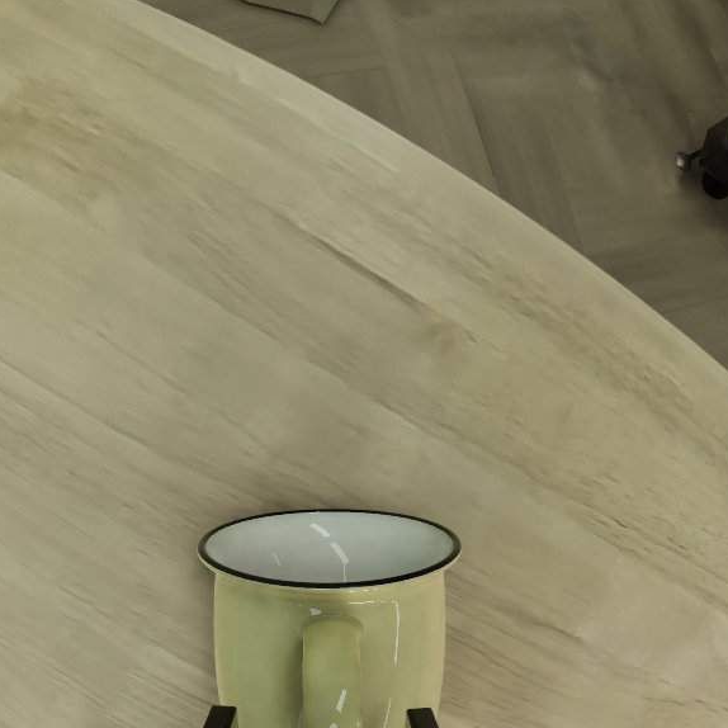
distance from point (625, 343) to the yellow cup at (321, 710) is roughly 236 mm
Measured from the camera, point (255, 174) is 267 mm away.
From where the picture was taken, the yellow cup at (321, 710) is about 134 mm away.
